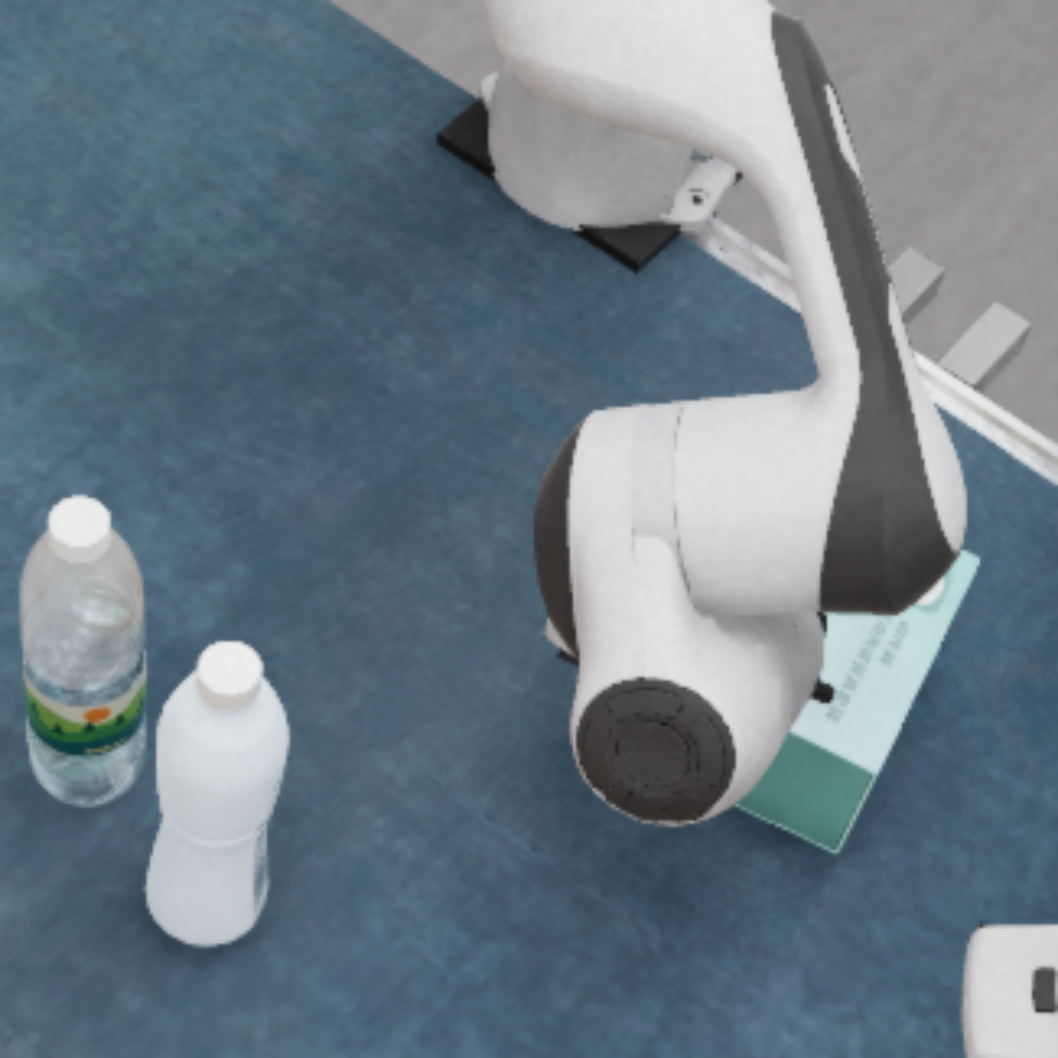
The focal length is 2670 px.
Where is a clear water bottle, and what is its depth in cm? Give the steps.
Pixel: (105, 636)
Opposite edges: (22, 671), (146, 665)
Size in pixels = √((146 - 22)² + (671 - 665)²) = 124 px
Real size ≈ 6.4 cm
Distance = focal length · real size / size in pixels = 2670 · 6.4 / 124 = 137.8 cm
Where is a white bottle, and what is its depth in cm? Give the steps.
Pixel: (222, 792)
Opposite edges: (159, 807), (269, 814)
Size in pixels = √((269 - 159)² + (814 - 807)²) = 110 px
Real size ≈ 5.5 cm
Distance = focal length · real size / size in pixels = 2670 · 5.5 / 110 = 133.5 cm
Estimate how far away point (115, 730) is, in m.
1.418
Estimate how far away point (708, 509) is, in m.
1.131
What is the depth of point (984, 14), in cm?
303.6
